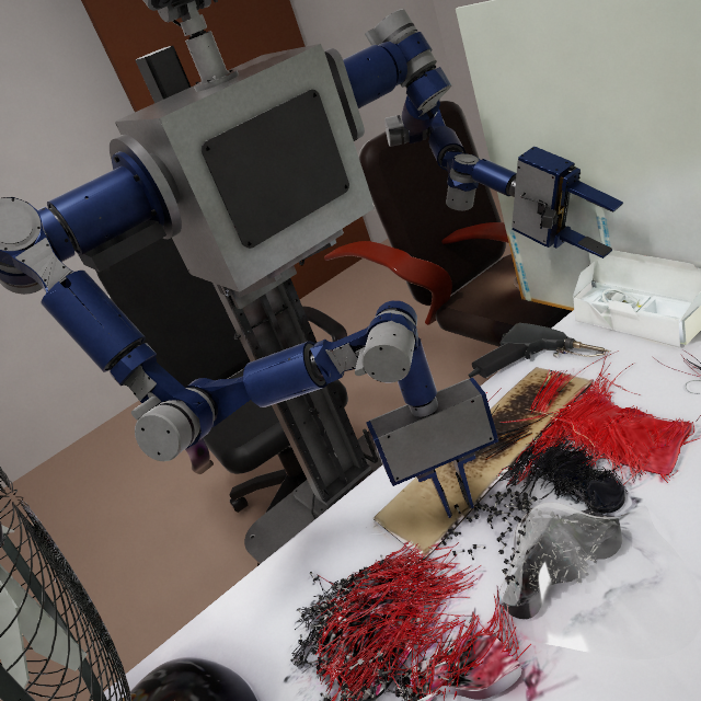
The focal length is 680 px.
What distance separates the tan rectangular board at (528, 390) from the camera? Give it in cm.
114 cm
Compare the depth of the open white box at (653, 307) and pixel (261, 365). Which is farther?
the open white box at (653, 307)
Farther one, pixel (320, 325) or the black fan at (203, 677)?
pixel (320, 325)
